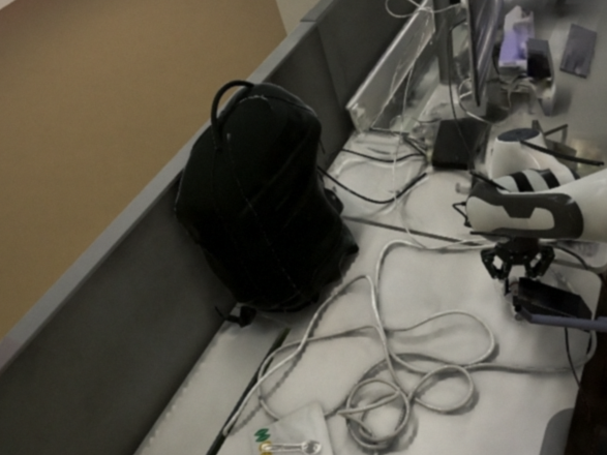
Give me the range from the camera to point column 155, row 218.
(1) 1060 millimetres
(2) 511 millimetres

1

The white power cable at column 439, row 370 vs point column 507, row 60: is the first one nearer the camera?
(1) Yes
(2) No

1

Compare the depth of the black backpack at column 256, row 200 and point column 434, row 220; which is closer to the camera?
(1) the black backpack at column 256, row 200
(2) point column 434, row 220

1

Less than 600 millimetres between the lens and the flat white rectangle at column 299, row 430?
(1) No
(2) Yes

1

